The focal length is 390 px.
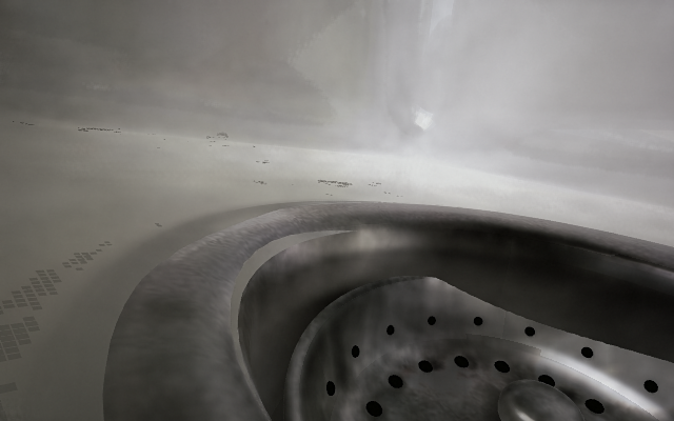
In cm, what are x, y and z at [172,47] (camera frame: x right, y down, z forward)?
(-10.4, -10.3, 24.4)

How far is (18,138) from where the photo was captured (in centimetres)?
11.8

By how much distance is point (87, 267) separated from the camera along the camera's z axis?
0.131 feet

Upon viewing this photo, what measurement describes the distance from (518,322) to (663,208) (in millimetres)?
105

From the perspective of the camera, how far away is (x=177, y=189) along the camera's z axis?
81mm

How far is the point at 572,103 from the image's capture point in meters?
0.23

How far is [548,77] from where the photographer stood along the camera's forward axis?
241 mm

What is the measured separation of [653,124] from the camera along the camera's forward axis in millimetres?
193

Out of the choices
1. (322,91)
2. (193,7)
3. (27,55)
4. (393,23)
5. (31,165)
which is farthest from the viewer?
(393,23)

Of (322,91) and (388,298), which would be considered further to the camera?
(322,91)

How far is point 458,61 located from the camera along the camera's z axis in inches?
11.96

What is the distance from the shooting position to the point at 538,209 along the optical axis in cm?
12.1

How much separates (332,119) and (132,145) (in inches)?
6.88

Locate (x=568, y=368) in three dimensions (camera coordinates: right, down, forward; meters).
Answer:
(0.053, 0.036, 0.088)

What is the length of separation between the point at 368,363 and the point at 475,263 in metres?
0.04

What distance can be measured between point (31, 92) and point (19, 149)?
0.440 feet

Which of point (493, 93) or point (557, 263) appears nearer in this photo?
point (557, 263)

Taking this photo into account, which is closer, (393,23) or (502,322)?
(502,322)

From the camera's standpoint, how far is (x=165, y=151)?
14.0cm

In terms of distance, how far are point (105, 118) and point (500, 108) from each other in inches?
9.67

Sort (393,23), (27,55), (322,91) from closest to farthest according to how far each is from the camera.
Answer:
(27,55) < (322,91) < (393,23)

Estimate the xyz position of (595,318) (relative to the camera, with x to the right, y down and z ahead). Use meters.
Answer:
(0.058, 0.024, 0.086)

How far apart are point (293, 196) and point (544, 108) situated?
0.21m
